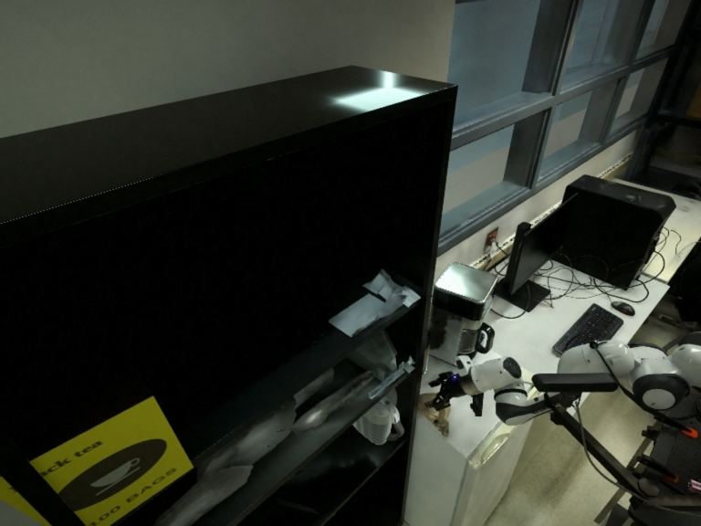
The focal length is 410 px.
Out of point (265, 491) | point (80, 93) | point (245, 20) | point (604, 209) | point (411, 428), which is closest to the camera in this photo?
point (80, 93)

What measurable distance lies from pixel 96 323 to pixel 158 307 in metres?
0.094

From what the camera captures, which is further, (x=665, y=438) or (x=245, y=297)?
(x=665, y=438)

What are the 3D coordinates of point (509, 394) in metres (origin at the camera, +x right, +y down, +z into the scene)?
(0.499, 0.413, 1.290)

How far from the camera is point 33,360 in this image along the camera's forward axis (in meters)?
0.601

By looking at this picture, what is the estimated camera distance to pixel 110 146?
1.878 ft

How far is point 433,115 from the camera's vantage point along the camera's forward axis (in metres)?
0.894

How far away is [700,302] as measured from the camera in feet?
7.759

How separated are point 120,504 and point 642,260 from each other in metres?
2.428

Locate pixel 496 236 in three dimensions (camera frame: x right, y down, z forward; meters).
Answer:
(0.842, -0.155, 2.368)

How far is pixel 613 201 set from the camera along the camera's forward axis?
2.123 meters

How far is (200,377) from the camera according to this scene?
0.785m

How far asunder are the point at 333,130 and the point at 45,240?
20.84 inches

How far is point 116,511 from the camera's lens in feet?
2.196

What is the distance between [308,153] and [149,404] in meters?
0.663

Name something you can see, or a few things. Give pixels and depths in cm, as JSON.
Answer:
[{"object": "black monitor", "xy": [546, 232], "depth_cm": 198.6}, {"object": "pitcher", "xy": [369, 424], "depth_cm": 146.4}, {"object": "crumpled pale gray sheet", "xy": [374, 287], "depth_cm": 115.7}]

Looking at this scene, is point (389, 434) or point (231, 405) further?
point (389, 434)

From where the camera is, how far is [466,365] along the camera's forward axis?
136.2cm
